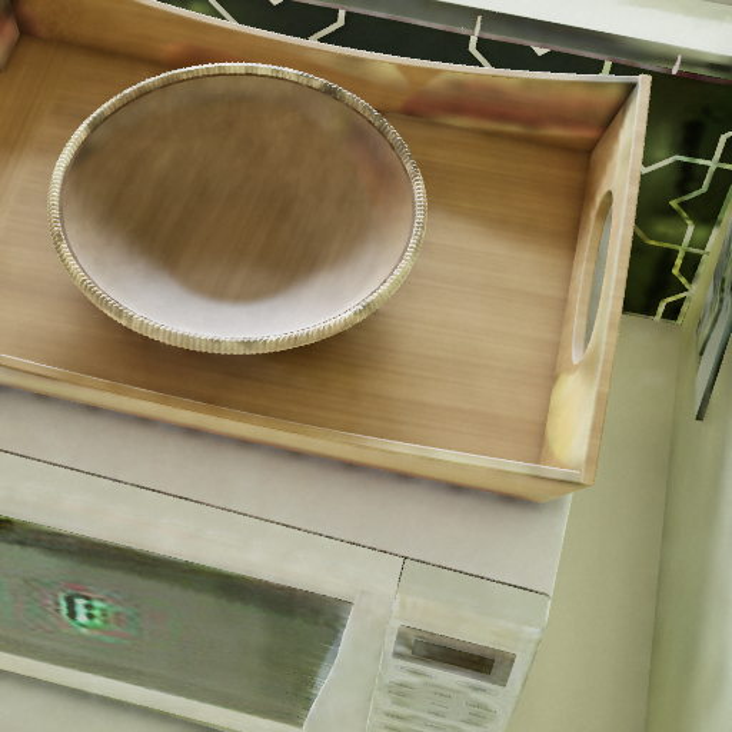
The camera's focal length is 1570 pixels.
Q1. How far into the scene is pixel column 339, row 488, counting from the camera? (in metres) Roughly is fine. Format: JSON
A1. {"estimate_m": 1.0}

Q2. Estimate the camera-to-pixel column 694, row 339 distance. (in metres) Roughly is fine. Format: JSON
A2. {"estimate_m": 1.4}

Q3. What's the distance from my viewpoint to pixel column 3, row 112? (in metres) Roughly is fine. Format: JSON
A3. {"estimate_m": 1.1}

